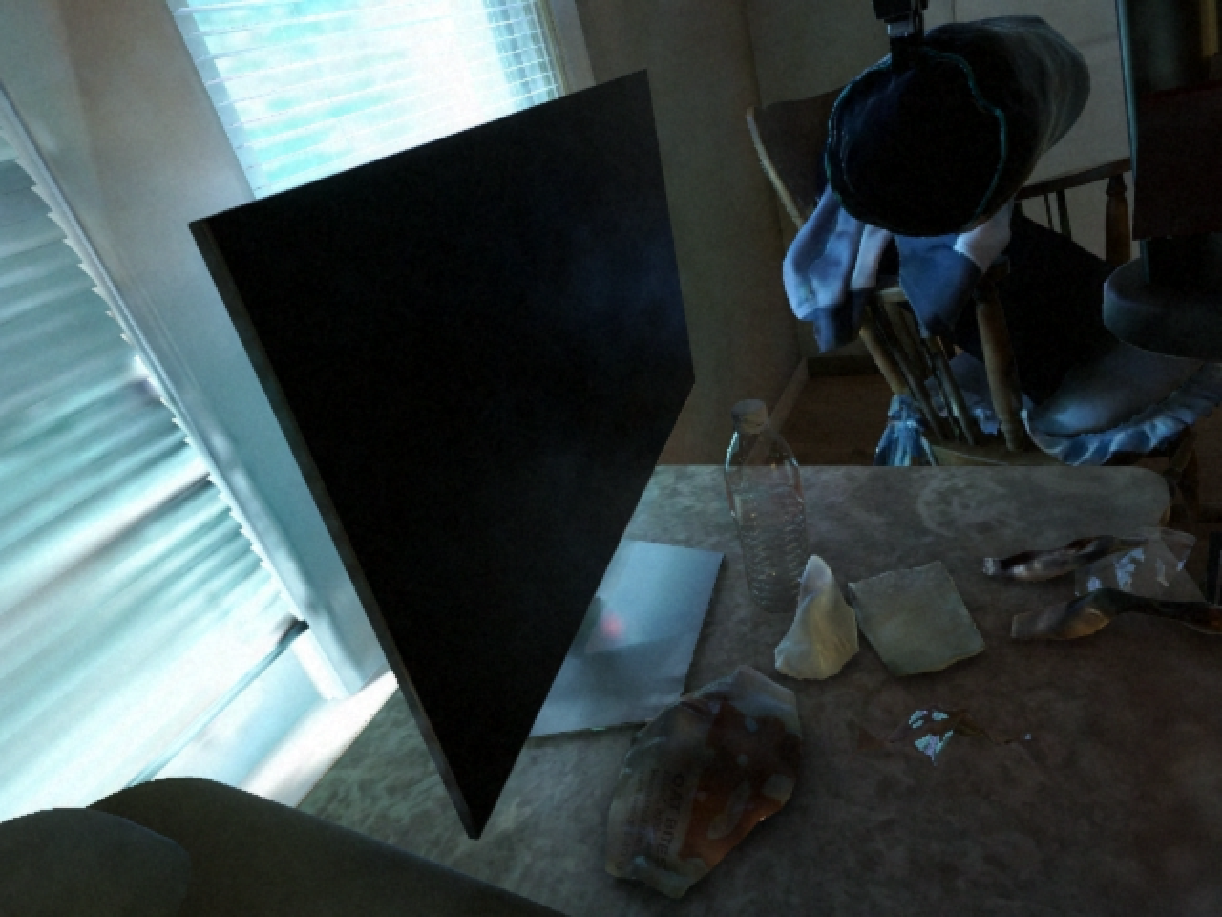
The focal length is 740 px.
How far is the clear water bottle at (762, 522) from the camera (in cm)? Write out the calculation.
True size ≈ 5.8 cm
Endpoints: (737, 527), (805, 514)
Size in pixels = sqrt((805 - 737)^2 + (527 - 514)^2) = 69 px
Depth = focal length * true size / size in pixels = 740 * 5.8 / 69 = 62.2 cm
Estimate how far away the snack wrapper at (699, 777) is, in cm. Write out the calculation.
True size ≈ 18.6 cm
Endpoints: (605, 861), (794, 694)
Size in pixels = sqrt((794 - 605)^2 + (861 - 694)^2) = 252 px
Depth = focal length * true size / size in pixels = 740 * 18.6 / 252 = 54.6 cm
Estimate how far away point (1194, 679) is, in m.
0.511
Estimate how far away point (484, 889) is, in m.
0.410
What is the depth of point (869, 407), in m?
2.058
